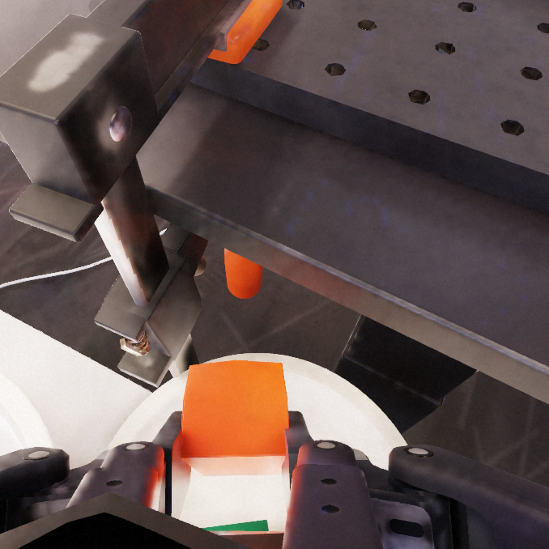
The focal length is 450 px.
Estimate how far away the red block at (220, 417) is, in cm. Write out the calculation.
Physical size ≈ 2.9 cm
Edge pixels: (182, 416), (288, 420)
Size in the image = √((288 − 182)² + (420 − 416)²) = 106 px
Depth = focal length × physical size / size in the image = 450 × 2.9 / 106 = 12.3 cm
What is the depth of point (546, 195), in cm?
11.5
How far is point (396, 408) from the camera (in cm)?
37.9
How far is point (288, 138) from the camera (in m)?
0.136
